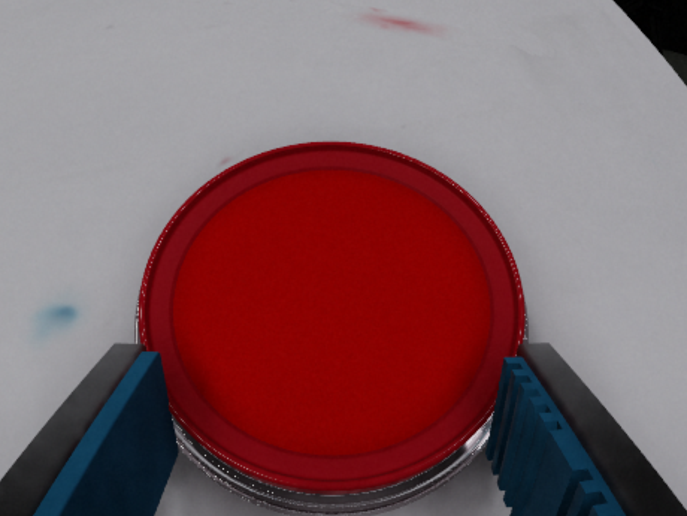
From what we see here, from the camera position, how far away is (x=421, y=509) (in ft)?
0.278

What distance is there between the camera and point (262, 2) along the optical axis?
176 millimetres

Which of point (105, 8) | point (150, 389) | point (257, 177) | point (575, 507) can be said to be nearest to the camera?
point (575, 507)

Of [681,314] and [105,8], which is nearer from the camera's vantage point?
[681,314]

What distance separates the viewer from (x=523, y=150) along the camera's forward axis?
5.33 inches

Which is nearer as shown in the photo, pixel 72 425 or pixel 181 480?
pixel 72 425

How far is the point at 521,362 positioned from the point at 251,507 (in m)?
0.057

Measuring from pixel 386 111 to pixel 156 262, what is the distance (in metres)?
0.082

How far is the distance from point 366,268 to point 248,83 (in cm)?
8.6

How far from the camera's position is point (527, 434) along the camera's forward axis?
0.063 meters

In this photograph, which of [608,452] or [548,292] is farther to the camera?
[548,292]

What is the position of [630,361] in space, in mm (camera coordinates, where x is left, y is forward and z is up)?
(-69, 102, -23)

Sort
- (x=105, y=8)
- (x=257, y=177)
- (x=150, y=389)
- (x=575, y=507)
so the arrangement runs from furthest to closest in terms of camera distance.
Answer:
(x=105, y=8), (x=257, y=177), (x=150, y=389), (x=575, y=507)

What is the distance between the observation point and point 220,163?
0.129 meters

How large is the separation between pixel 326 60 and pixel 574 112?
8.4 centimetres

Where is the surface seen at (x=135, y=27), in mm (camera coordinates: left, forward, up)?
(81, 169, 93)

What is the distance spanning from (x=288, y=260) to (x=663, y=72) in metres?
0.183

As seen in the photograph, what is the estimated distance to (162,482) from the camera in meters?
0.070

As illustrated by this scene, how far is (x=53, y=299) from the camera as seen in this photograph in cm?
10.6

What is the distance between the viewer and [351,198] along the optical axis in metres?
0.103

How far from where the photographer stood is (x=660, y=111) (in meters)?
0.153

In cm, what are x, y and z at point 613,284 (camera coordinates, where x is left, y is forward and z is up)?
(-6.9, 11.3, -0.6)
